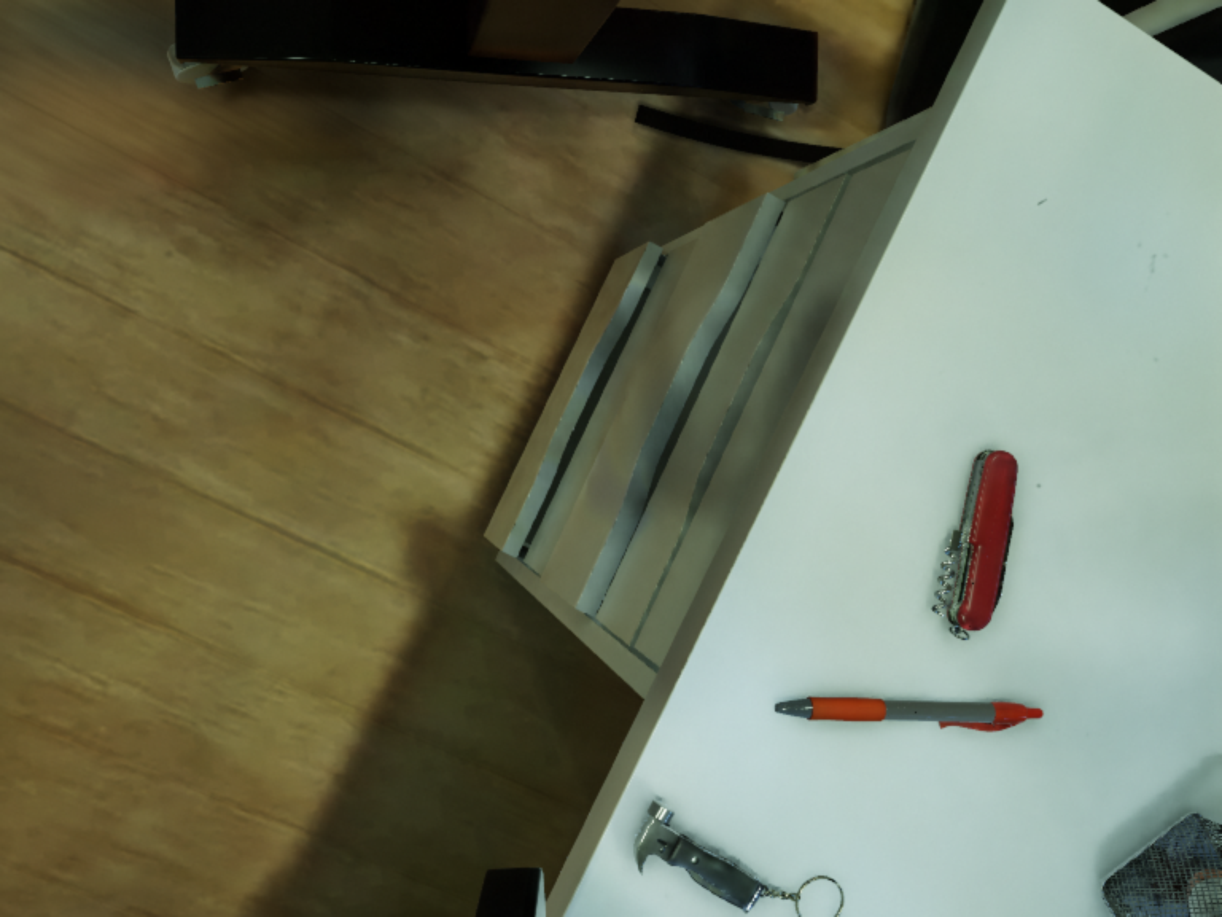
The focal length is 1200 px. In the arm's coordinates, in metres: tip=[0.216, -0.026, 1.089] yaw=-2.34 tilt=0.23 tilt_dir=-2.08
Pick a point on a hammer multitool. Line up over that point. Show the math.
Hammer multitool: pixel (742, 897)
Going straight down, the gripper lands at: (405, 466)
Error right in the picture ~ 0.108 m
Error up in the picture ~ -0.174 m
Picture right, in the arm's axes = (cos(yaw), sin(yaw)) = (cos(-2.34), sin(-2.34)) = (-0.696, -0.718)
Picture up, in the arm's axes = (-sin(yaw), cos(yaw)) = (0.718, -0.696)
Move = error right * picture right + error up * picture up = 0.108 * (-0.696, -0.718) + (-0.174) * (0.718, -0.696) = (-0.200, 0.044) m
Goal = tip + move = (0.216, -0.026) + (-0.200, 0.044) = (0.016, 0.018) m
Distance to move = sqrt((-0.200)**2 + 0.044**2) = 0.205 m
Lined up before moving (within 0.02 m)? 0.205 >= 0.02, so no
